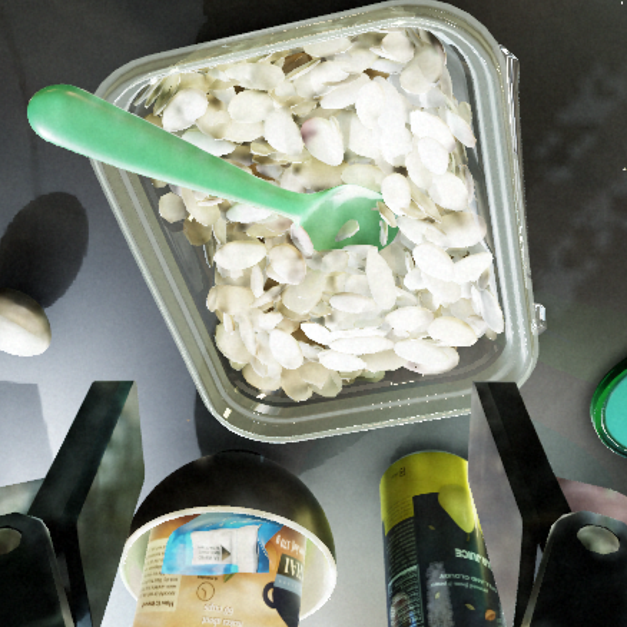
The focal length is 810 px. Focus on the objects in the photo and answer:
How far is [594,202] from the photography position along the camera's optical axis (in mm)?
362

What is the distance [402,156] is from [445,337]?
0.274 feet

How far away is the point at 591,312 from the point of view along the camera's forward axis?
1.326 ft

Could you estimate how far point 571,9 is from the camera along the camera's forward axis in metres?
0.304

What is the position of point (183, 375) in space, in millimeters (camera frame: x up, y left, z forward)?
(-32, 69, 438)

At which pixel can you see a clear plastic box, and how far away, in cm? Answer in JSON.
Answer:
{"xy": [181, 307], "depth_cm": 32.5}

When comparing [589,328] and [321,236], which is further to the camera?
[589,328]

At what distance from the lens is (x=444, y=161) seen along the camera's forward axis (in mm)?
299

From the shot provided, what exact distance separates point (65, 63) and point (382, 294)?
0.160m

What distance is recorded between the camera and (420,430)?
0.463 m

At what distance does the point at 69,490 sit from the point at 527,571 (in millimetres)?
65

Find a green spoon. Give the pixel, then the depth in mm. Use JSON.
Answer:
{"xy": [324, 216], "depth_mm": 327}

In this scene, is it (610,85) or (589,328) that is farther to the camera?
(589,328)

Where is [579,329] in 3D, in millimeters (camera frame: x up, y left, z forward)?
(-8, -134, 412)

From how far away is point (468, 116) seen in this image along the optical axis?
284 millimetres

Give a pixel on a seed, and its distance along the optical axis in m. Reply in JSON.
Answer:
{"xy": [188, 106], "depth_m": 0.285}

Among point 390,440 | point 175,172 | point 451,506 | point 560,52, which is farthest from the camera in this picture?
point 390,440

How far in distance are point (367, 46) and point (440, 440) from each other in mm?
251

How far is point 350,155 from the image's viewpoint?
1.028 ft

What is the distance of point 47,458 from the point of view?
48.5cm
